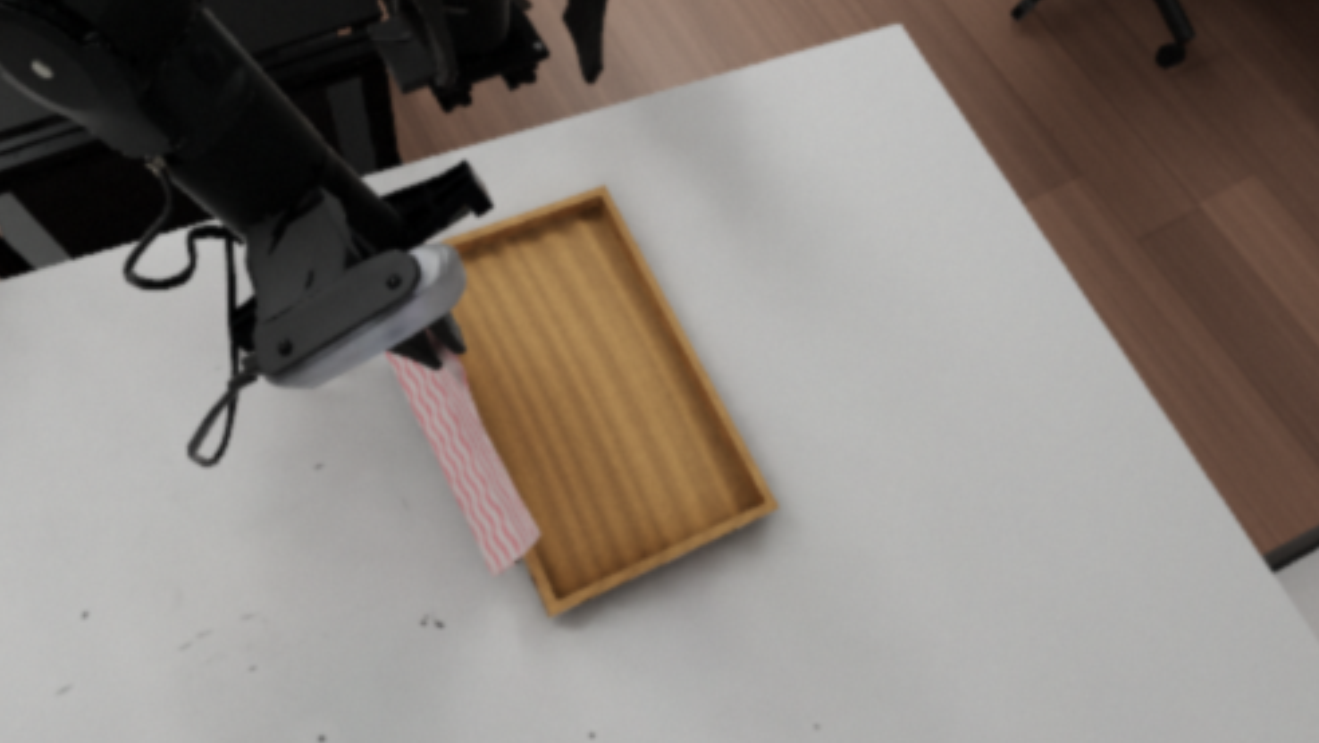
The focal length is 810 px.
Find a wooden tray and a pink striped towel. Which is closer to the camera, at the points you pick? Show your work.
Wooden tray: pixel (655, 301), depth ~ 70.2 cm
Pink striped towel: pixel (446, 403), depth ~ 57.5 cm
Compare the depths: 57.5 < 70.2
Closer to the camera: pink striped towel
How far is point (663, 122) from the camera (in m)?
0.794
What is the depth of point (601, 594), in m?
0.630
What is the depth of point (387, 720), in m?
0.582
